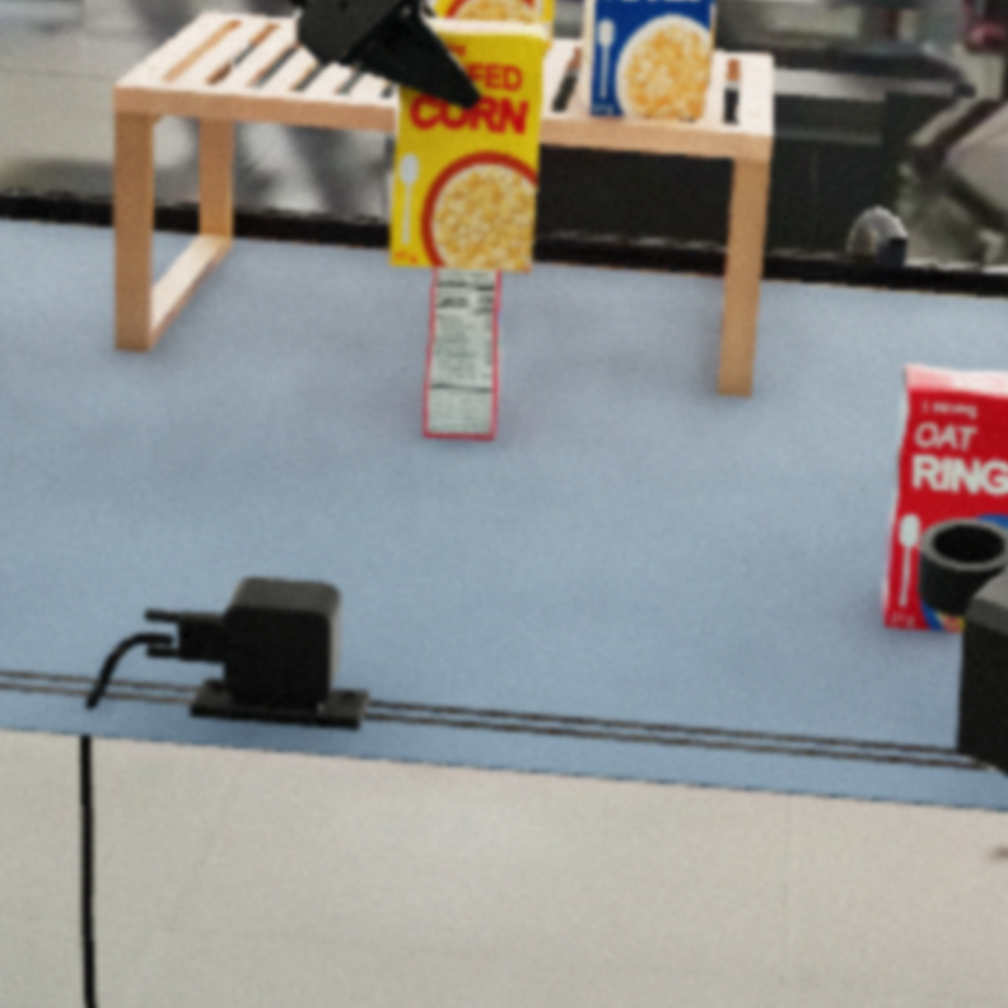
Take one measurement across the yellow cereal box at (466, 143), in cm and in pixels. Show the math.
Physical size: about 13.1 cm
Opposite edges: (460, 268), (473, 21)
Size in pixels = sqrt((473 - 460)^2 + (268 - 21)^2) = 247 px
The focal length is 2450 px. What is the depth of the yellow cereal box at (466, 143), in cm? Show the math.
Distance = focal length * physical size / size in pixels = 2450 * 13.1 / 247 = 129.9 cm
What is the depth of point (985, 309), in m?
1.76
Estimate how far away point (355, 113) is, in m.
1.48
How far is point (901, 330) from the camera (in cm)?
169.7
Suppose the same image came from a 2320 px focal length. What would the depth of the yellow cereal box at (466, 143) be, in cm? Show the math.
Distance = focal length * physical size / size in pixels = 2320 * 13.1 / 247 = 123.0 cm
